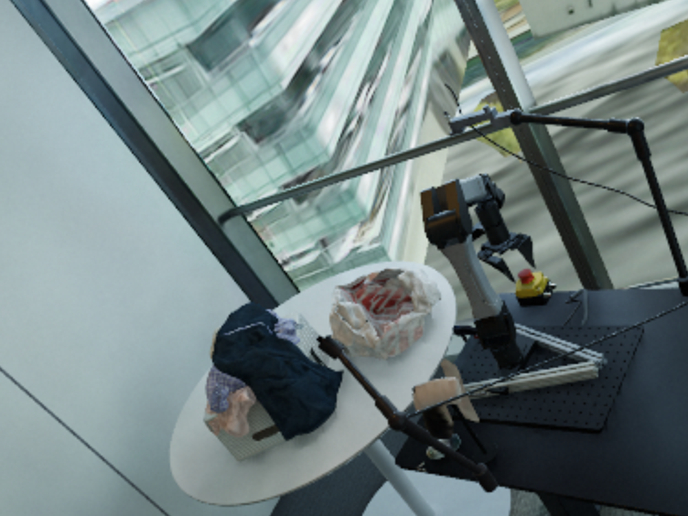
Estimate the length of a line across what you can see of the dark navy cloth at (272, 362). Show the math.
Real size ~ 40.4 cm
Edge pixels: (227, 317), (328, 418)
Apparent size = sqrt((328 - 227)**2 + (418 - 317)**2) = 143 px
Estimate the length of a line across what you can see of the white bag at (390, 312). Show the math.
Real size ~ 26.3 cm
Edge pixels: (333, 307), (424, 316)
Apparent size = sqrt((424 - 333)**2 + (316 - 307)**2) = 91 px
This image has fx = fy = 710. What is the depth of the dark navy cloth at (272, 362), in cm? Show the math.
Distance from the camera = focal length * real size / apparent size = 710 * 40.4 / 143 = 200.6 cm
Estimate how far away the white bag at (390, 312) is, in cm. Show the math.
Distance from the camera = focal length * real size / apparent size = 710 * 26.3 / 91 = 205.2 cm
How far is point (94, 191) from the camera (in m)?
2.551
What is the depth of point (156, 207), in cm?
276.0
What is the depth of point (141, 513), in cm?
257.5
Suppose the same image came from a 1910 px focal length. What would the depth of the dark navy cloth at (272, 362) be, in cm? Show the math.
Distance from the camera = focal length * real size / apparent size = 1910 * 40.4 / 143 = 539.6 cm
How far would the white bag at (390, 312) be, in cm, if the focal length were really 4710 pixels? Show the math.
Distance from the camera = focal length * real size / apparent size = 4710 * 26.3 / 91 = 1361.2 cm
